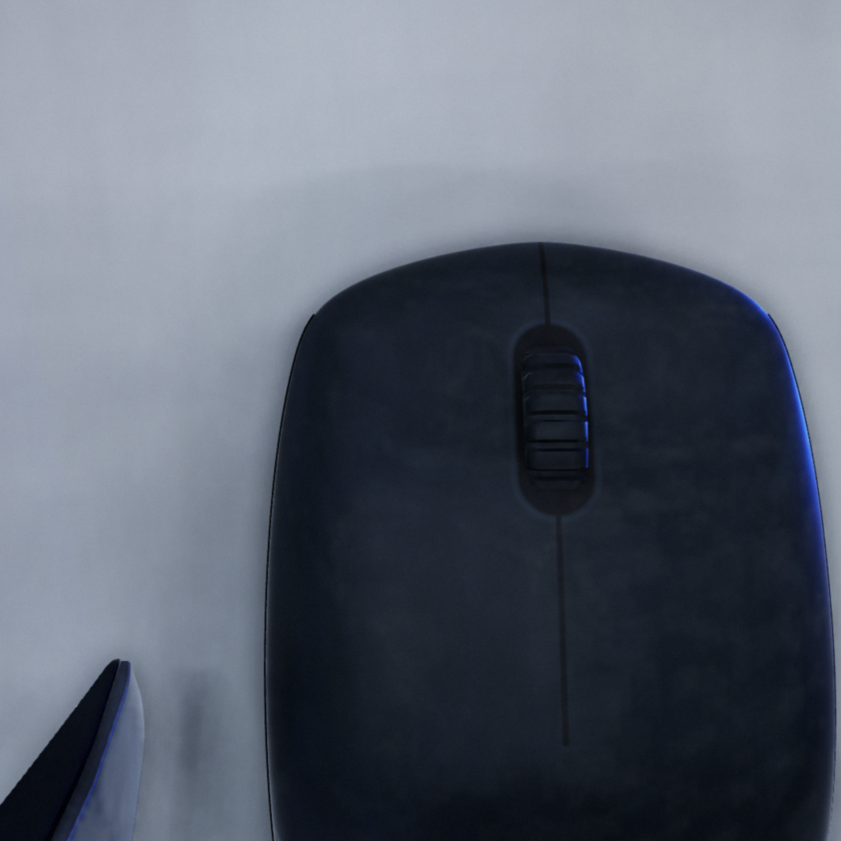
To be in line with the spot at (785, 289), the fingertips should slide 3.3 centimetres right.
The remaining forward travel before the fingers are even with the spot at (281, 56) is 6.4 centimetres.
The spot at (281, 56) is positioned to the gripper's left.
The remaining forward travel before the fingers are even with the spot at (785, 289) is 4.4 centimetres.
